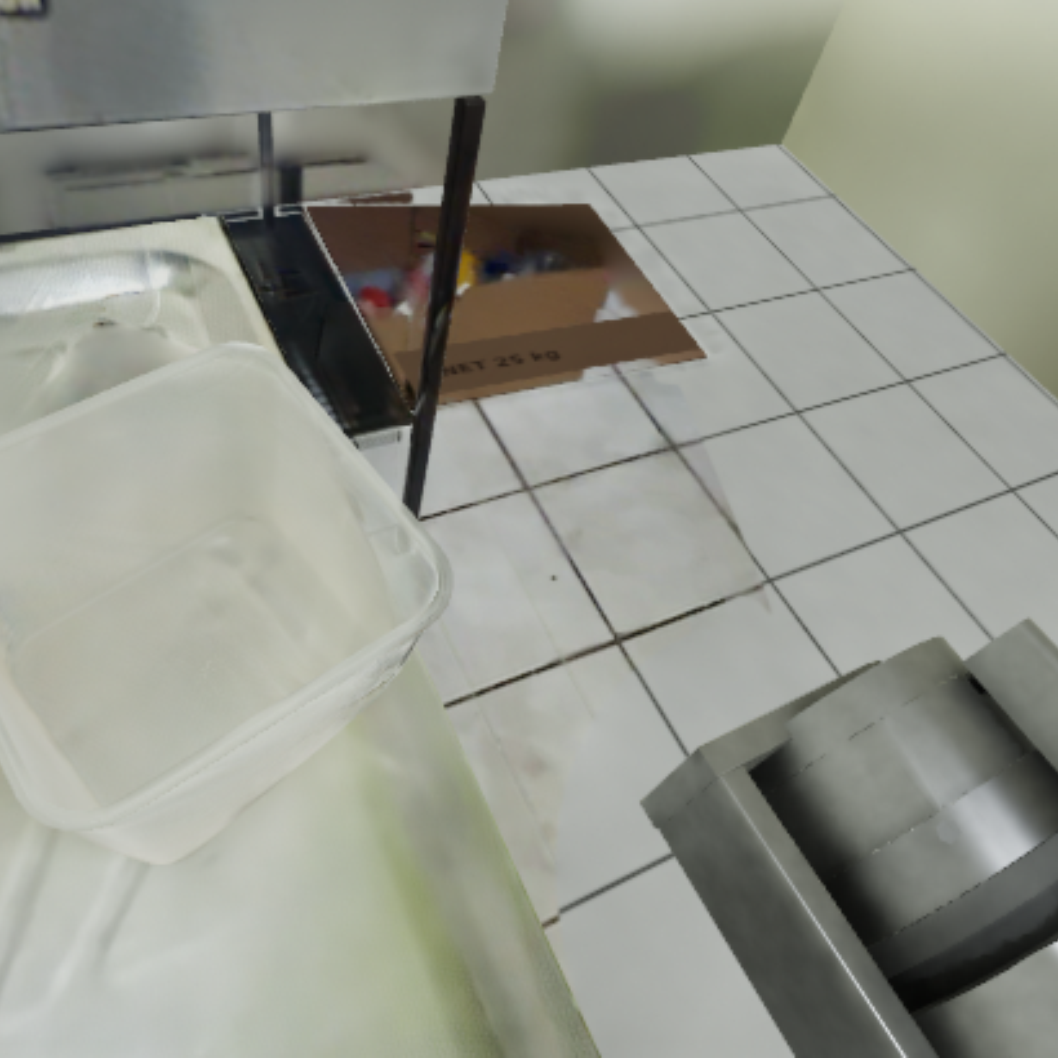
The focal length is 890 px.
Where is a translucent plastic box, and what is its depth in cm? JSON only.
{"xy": [112, 587], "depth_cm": 35.5}
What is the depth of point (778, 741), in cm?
18.3
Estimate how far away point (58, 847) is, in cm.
30.1
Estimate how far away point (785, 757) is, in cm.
18.5
